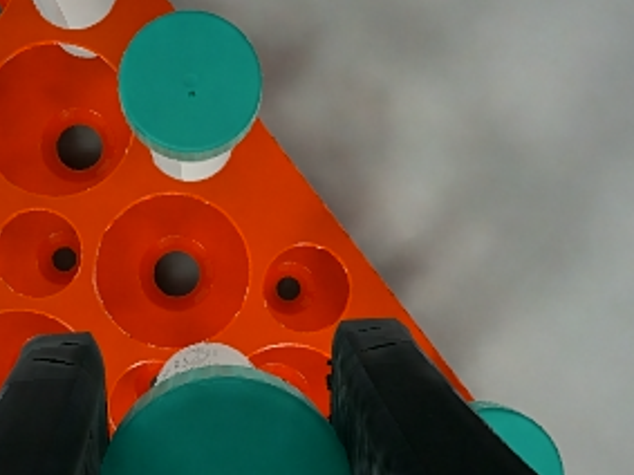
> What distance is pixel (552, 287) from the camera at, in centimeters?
around 32.0 centimeters
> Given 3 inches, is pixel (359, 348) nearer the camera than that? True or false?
false
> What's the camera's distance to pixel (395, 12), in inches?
around 12.6 inches
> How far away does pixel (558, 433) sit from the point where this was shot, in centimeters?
around 31.9 centimeters
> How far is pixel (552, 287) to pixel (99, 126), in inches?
around 4.4 inches
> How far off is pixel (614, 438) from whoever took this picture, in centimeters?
around 32.0 centimeters
